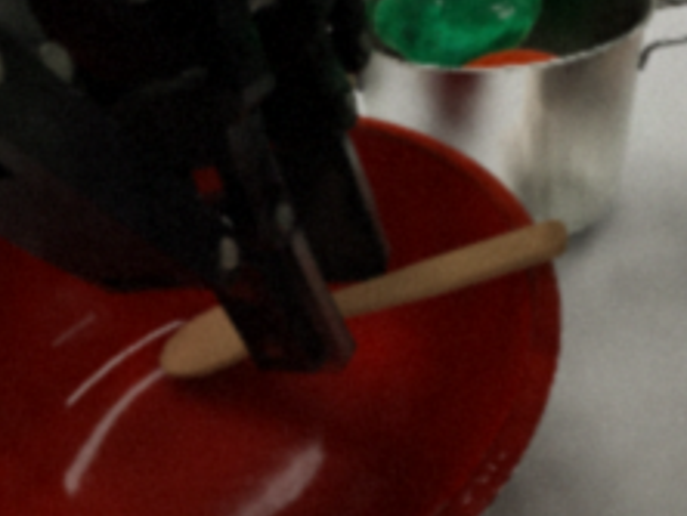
Depth-wise, which is further back, point (x=236, y=88) or the small wooden spoon located at (x=552, y=239)?
Options: the small wooden spoon located at (x=552, y=239) | point (x=236, y=88)
-> the small wooden spoon located at (x=552, y=239)
Which is farther from the spot the photo was taken from, point (x=233, y=508) or the green toy vegetable located at (x=459, y=16)?
Options: the green toy vegetable located at (x=459, y=16) | point (x=233, y=508)
-> the green toy vegetable located at (x=459, y=16)
What's the distance to point (x=224, y=375) from the camera position?
Options: 205 millimeters | 107 millimeters
-> 205 millimeters
Camera-to-point (x=546, y=499) range?
Options: 169 millimeters | 268 millimeters | 106 millimeters | 67 millimeters
-> 169 millimeters
How far does point (x=564, y=84) lie from the point of view of this shot?
Options: 113 millimeters | 199 millimeters
-> 199 millimeters
distance the green toy vegetable located at (x=459, y=16) and point (x=564, y=84)
Options: 30 millimeters | 46 millimeters | 105 millimeters | 70 millimeters
-> 46 millimeters
Please tell me the depth of point (x=462, y=267) as seen from the camera.
Options: 304 millimeters | 154 millimeters
-> 154 millimeters
